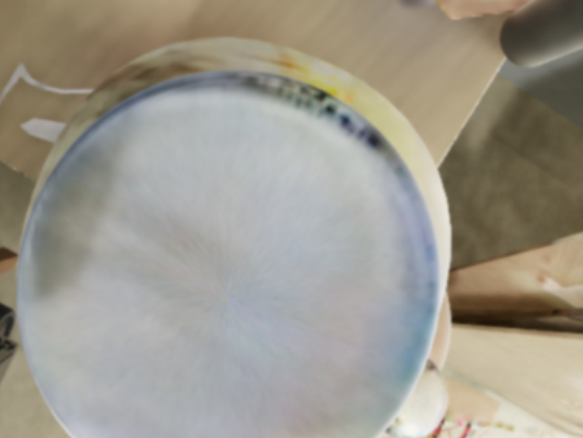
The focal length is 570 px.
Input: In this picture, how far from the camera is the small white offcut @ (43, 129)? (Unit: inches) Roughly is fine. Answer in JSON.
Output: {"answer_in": 10}
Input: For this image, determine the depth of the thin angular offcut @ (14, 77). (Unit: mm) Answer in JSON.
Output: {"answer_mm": 241}
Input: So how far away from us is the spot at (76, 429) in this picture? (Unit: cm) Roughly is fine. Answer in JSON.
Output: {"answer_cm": 10}
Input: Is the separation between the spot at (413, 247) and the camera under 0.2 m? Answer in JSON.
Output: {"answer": true}
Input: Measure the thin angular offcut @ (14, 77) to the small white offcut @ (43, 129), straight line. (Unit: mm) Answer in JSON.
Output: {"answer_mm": 25}
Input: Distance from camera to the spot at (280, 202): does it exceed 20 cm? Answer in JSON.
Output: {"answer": false}
